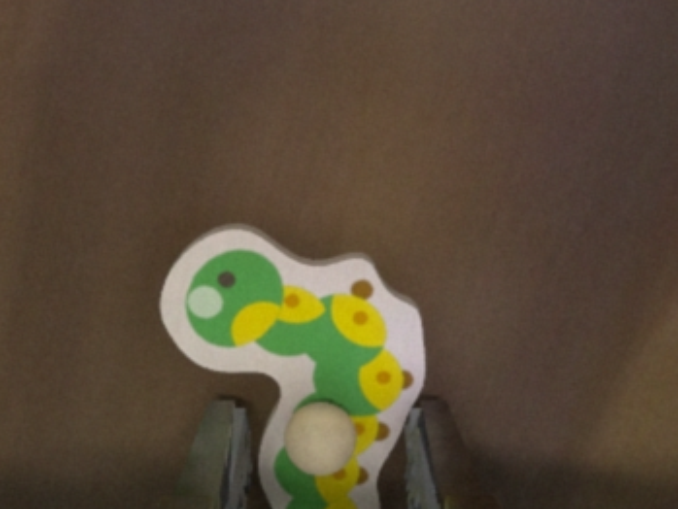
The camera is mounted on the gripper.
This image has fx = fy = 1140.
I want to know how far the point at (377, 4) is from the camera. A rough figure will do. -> It's about 0.18 meters away.
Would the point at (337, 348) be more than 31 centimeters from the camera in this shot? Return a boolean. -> false
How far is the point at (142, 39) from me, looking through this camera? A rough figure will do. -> Roughly 0.19 meters from the viewpoint.
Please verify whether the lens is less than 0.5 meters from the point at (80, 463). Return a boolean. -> true
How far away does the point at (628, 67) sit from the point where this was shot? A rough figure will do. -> Close to 0.19 meters.
